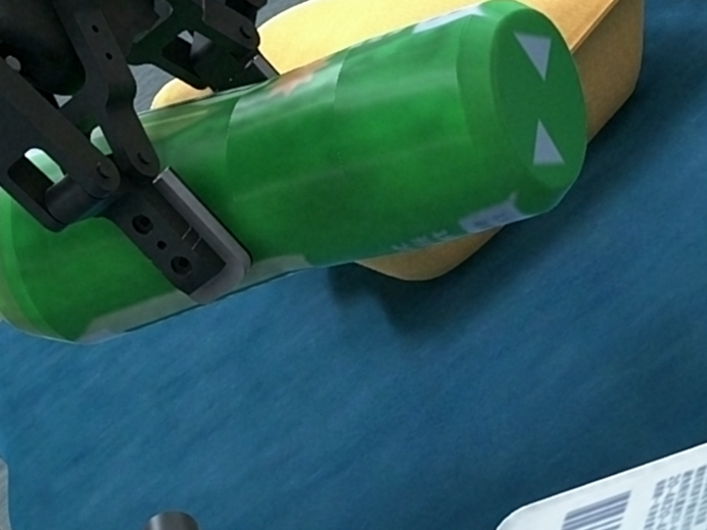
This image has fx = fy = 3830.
Question: what depth is pixel 111,95 at
Answer in meters. Digits only.
Answer: 1.07

Question: please estimate depth for pixel 132,101
Answer in meters. Digits only.
Answer: 1.08

Question: depth of pixel 282,18
Answer in meters. Digits only.
Answer: 1.32

